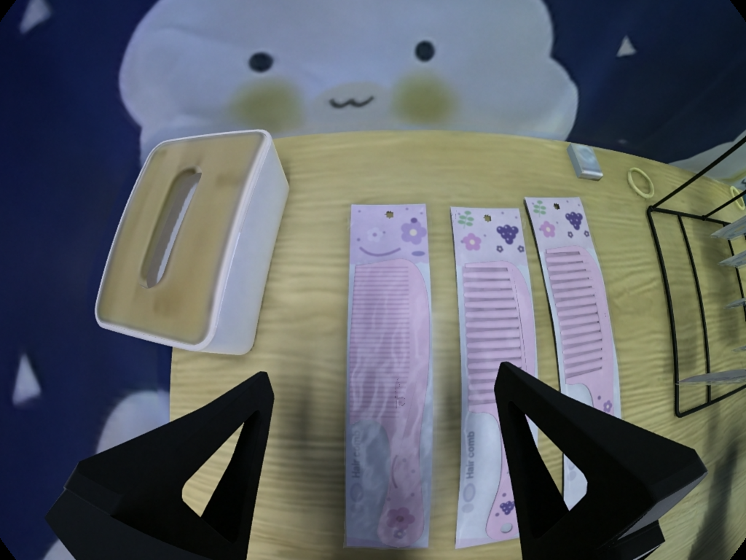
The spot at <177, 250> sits 15.6 centimeters from the gripper's fingertips.
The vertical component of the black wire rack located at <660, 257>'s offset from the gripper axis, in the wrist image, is 1.0 centimeters up.
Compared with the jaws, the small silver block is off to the right.
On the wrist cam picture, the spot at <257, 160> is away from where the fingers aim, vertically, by 7.1 centimeters up.
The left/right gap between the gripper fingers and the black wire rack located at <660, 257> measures 26.9 centimeters to the right.
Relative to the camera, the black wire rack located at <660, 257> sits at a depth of 21.0 centimeters.
